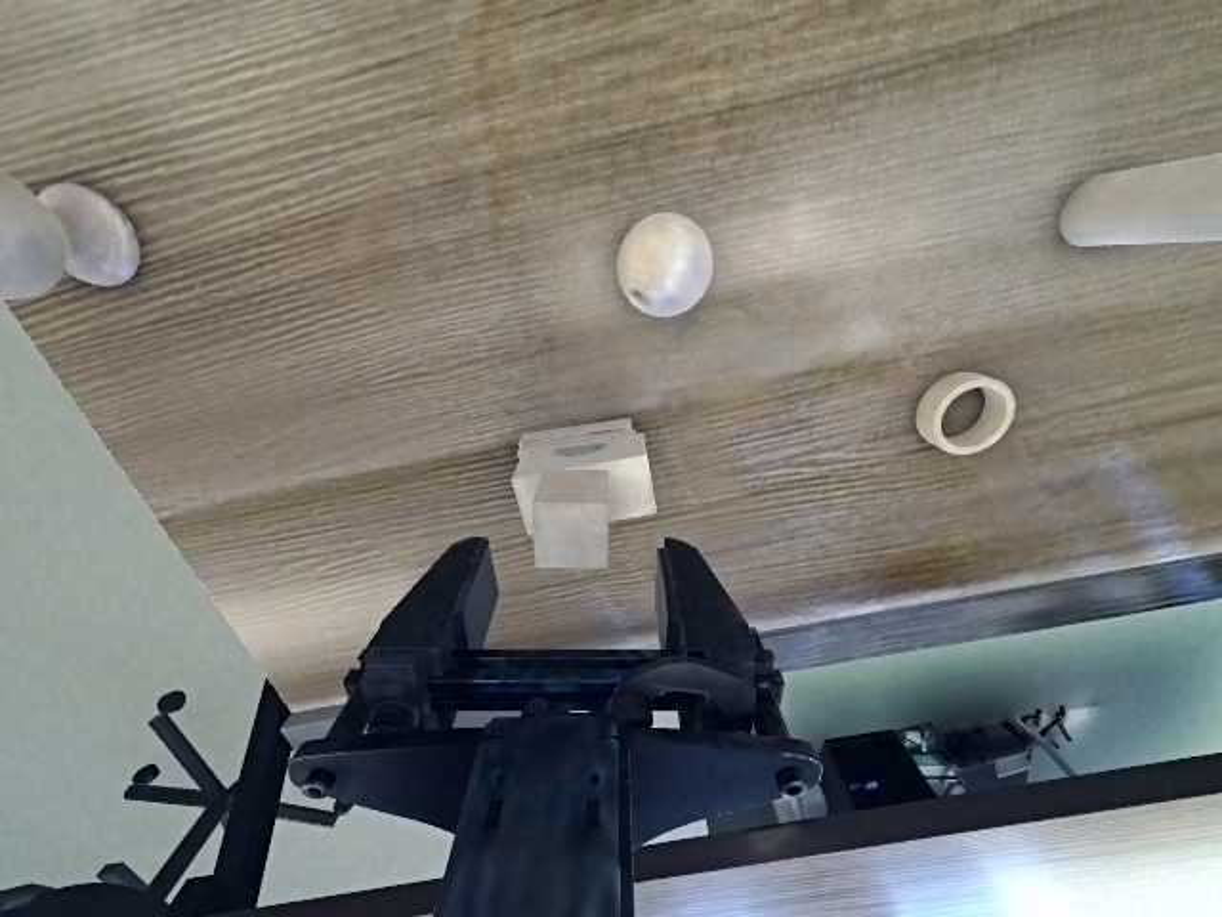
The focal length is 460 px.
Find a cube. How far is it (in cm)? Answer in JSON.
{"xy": [575, 501], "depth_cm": 17.5}
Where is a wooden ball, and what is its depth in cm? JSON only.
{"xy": [655, 251], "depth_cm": 18.6}
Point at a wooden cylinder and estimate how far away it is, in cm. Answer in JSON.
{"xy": [1137, 193], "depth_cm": 18.6}
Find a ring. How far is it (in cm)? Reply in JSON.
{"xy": [1003, 402], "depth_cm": 23.9}
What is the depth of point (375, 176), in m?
0.211
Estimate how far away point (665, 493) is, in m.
0.274
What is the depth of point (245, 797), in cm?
30.8
